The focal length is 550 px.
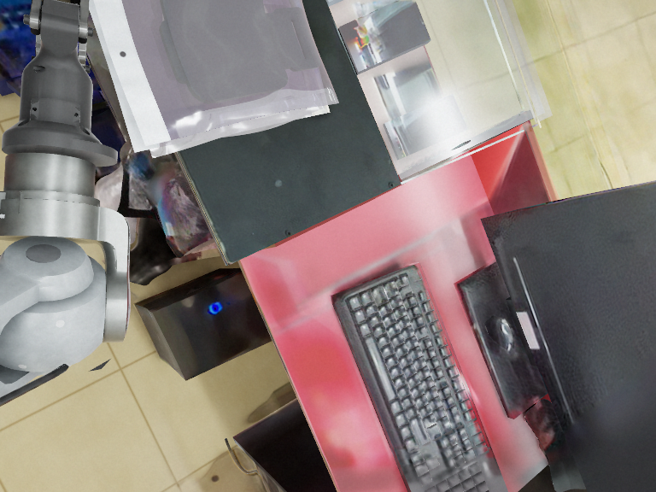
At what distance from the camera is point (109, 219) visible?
42.3 cm

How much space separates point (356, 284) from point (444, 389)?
0.751ft

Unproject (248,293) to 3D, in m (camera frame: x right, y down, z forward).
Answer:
(-0.181, 0.108, 1.256)

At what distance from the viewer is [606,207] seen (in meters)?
0.756

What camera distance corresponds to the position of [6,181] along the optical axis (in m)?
0.399

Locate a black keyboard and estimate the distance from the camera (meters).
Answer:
(422, 352), 0.889 meters

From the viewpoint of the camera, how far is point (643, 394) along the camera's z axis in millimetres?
815

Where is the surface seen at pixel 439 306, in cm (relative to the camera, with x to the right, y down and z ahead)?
(18.9, 10.2, 93.2)

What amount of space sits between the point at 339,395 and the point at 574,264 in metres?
0.403

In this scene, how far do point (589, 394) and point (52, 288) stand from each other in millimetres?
815

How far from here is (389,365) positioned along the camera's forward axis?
0.864 m

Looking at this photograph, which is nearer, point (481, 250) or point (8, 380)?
point (8, 380)

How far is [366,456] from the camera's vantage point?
0.857 meters

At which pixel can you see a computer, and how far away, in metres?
(209, 335), 1.224 metres

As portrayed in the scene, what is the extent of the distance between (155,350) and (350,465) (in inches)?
35.77

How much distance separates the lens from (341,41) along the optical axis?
2.355 feet

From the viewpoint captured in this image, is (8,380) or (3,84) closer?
(8,380)

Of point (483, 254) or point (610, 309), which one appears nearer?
point (610, 309)

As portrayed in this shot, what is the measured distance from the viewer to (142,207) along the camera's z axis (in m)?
1.105
